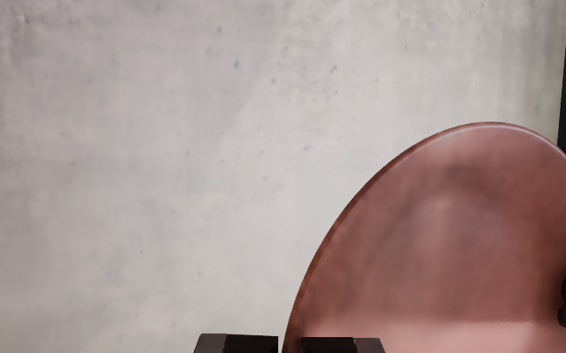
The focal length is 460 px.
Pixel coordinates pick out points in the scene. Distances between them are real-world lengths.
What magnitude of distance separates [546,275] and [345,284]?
0.222ft

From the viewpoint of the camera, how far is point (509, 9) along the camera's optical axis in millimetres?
1063

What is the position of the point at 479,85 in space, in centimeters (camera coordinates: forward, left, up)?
(104.1, -44.1, 20.5)

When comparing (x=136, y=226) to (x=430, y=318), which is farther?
(x=136, y=226)

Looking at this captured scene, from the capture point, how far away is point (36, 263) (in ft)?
1.961

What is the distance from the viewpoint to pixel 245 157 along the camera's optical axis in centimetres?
74.5

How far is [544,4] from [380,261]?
1280 millimetres

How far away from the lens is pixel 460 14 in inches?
38.40

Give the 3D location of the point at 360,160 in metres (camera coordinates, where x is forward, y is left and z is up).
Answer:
(0.882, -0.148, 0.030)

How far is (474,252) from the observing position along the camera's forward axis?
0.380 feet

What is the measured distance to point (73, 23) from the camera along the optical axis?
0.581 meters

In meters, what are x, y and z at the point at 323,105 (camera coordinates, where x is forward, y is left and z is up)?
(0.817, -0.072, 0.125)

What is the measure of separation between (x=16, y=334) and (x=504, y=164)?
2.161 feet

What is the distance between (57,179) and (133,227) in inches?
4.84

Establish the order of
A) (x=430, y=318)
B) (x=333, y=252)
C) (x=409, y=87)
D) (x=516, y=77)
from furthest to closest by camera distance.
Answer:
(x=516, y=77) > (x=409, y=87) > (x=430, y=318) > (x=333, y=252)

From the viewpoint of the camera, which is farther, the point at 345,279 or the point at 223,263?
the point at 223,263

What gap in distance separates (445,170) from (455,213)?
0.014 m

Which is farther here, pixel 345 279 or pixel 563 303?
pixel 563 303

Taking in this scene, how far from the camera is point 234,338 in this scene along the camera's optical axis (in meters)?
0.085

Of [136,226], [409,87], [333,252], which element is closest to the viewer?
[333,252]

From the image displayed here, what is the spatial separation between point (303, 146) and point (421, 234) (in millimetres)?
701

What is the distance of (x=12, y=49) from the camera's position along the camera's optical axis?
549 mm

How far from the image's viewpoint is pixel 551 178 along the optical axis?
0.383 ft
